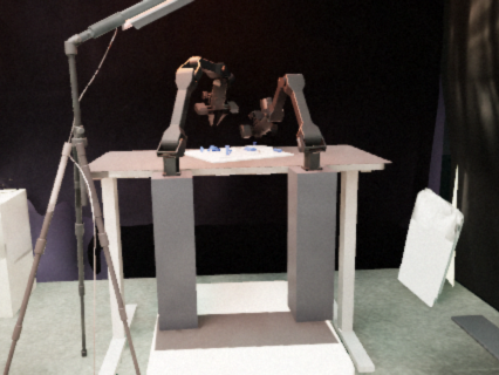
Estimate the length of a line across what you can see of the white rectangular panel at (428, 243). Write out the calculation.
Actual size: about 55.1 cm
Edges: (416, 295), (440, 198)
Apparent size = sqrt((440 - 416)^2 + (295 - 198)^2) = 100 px
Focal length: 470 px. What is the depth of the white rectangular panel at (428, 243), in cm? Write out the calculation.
Distance = focal length * actual size / apparent size = 470 * 55.1 / 100 = 259.0 cm
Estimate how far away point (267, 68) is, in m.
2.585
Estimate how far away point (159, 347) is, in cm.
159.2
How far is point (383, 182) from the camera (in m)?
2.865
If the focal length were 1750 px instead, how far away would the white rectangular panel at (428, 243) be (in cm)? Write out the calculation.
Distance = focal length * actual size / apparent size = 1750 * 55.1 / 100 = 964.2 cm
